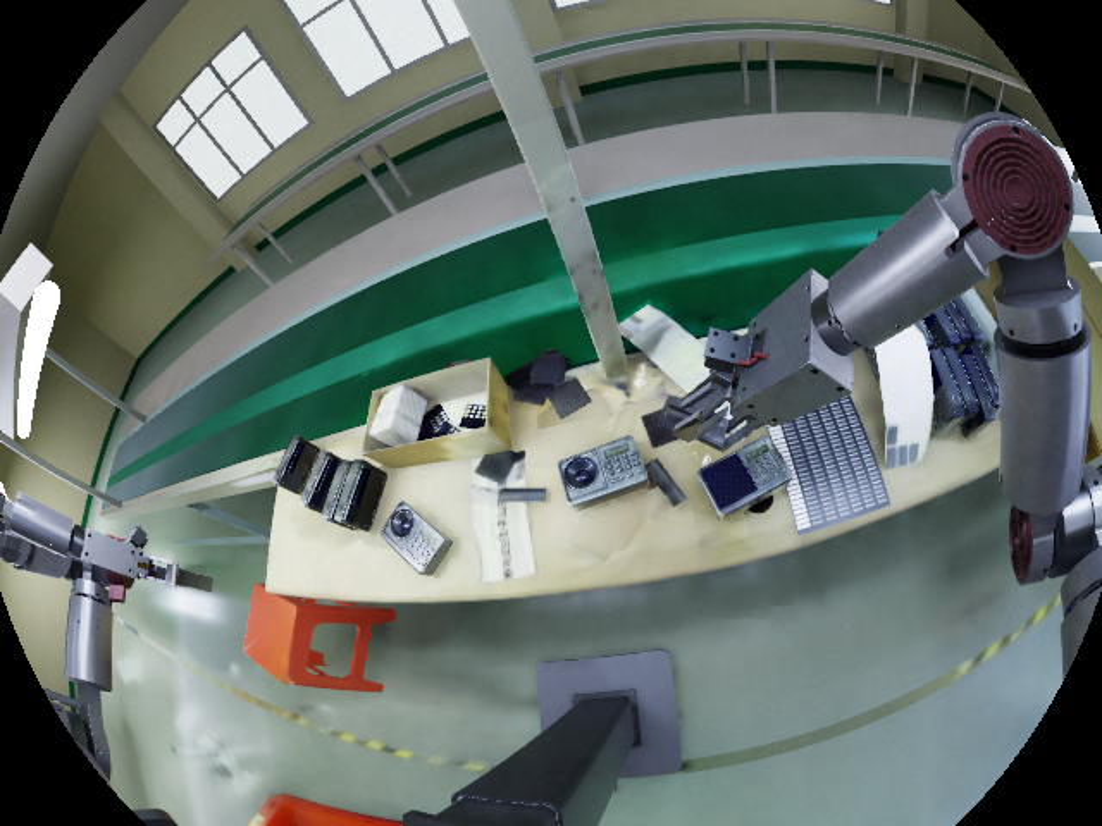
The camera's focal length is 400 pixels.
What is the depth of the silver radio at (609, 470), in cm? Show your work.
Real size ≈ 10.9 cm
Opposite edges: (563, 488), (642, 459)
Apparent size = sqrt((642 - 563)^2 + (488 - 459)^2) = 84 px
Distance from the camera = focal length * real size / apparent size = 400 * 10.9 / 84 = 51.9 cm
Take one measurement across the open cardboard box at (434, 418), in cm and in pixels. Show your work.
Real size ≈ 14.1 cm
Opposite edges: (426, 375), (442, 460)
Apparent size = sqrt((442 - 426)^2 + (460 - 375)^2) = 86 px
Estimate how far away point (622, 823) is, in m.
0.757
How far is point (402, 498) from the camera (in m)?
0.621
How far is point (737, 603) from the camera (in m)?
1.024
